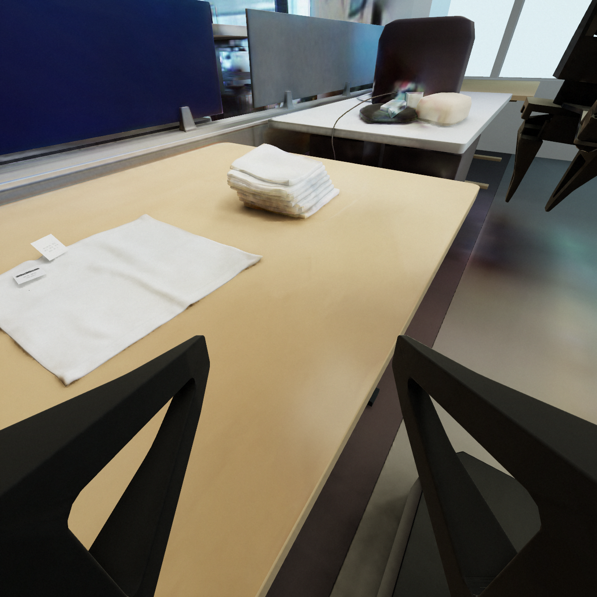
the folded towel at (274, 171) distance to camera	600 millimetres
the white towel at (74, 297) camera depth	405 millimetres
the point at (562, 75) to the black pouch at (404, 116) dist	1004 millimetres
